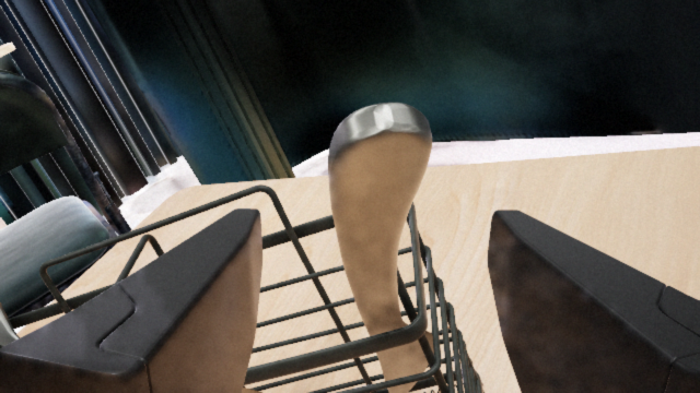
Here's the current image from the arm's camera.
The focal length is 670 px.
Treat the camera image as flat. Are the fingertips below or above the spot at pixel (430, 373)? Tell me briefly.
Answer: In the camera image, the fingertips are above the spot at pixel (430, 373).
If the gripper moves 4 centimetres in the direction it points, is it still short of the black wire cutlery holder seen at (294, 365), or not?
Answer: Yes
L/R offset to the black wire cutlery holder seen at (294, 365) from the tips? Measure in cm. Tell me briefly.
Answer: Just about 2.0 centimetres left.
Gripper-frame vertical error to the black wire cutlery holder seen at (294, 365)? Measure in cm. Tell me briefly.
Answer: It's 7.9 centimetres down in the gripper's frame.
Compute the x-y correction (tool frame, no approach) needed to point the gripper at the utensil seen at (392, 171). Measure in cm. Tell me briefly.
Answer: That's 0.3 centimetres right and 0.9 centimetres up.
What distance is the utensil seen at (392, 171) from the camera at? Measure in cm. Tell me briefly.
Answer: Roughly 11.5 centimetres.
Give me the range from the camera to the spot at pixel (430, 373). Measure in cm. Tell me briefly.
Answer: The depth is 20.6 centimetres.
